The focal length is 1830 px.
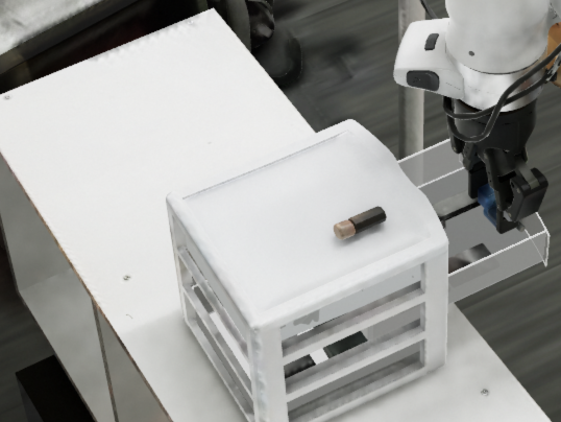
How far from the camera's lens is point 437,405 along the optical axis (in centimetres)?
169.2

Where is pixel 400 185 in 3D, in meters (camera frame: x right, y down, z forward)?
(0.108, -0.023, 1.642)

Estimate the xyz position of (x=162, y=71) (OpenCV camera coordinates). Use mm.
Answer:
(-130, -153, 2007)

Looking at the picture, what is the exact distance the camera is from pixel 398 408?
1.69 meters

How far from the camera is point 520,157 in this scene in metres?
1.63

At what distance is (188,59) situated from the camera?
2.02m

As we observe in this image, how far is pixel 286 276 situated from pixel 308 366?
14.6 cm

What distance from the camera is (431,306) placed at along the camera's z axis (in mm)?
1646

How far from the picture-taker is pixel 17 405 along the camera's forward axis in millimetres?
2765

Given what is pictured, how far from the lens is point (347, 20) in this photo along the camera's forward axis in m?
3.29

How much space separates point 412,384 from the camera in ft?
5.61

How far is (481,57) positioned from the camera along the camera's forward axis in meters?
1.53

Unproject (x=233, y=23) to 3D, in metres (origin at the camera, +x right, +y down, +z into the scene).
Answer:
(-0.082, -0.324, 3.161)
